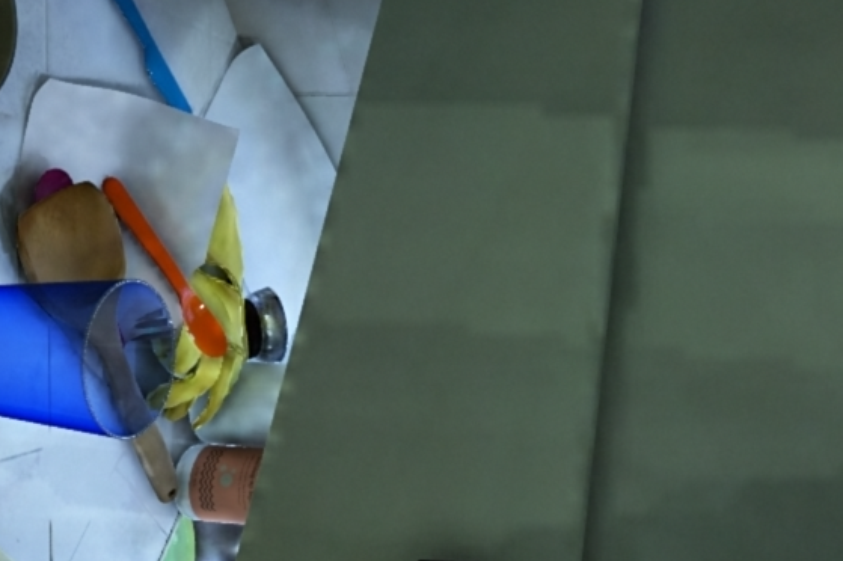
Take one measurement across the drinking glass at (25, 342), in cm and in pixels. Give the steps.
Real size ≈ 7.3 cm
Endpoints: (25, 283), (25, 420)
Size in the image = 420 − 283 = 137 px
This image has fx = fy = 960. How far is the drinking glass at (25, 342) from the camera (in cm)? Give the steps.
Depth = focal length × real size / size in the image = 960 × 7.3 / 137 = 51.2 cm
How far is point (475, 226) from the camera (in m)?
0.227
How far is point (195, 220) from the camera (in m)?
0.756
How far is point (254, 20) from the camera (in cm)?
87.4
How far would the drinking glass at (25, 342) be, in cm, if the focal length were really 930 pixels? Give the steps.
Depth = focal length × real size / size in the image = 930 × 7.3 / 137 = 49.6 cm
